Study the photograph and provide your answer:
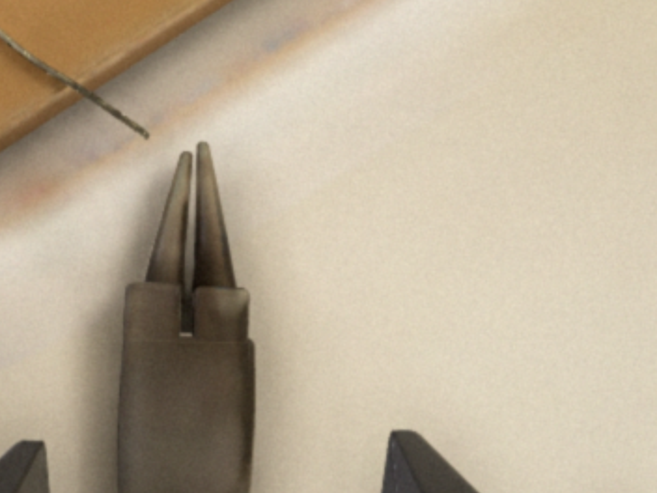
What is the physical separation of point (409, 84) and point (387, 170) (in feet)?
0.04

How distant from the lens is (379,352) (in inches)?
5.17

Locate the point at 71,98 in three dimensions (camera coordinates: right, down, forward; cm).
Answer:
(-3.3, -1.9, 12.2)

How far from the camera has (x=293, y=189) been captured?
13.0 cm

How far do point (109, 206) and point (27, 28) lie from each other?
25 millimetres

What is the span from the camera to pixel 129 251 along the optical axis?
127 millimetres

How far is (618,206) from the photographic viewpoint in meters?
0.14

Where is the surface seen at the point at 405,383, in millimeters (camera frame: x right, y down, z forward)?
(10, 18, 132)

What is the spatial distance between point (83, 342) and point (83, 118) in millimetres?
30

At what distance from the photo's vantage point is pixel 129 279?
0.13 m

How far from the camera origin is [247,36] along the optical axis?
0.13 m

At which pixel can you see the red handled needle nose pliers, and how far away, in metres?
(209,436), 0.119 metres

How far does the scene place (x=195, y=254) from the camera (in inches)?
4.85

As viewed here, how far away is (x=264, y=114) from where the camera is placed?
0.427 ft

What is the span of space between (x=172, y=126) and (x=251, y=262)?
2.1 cm
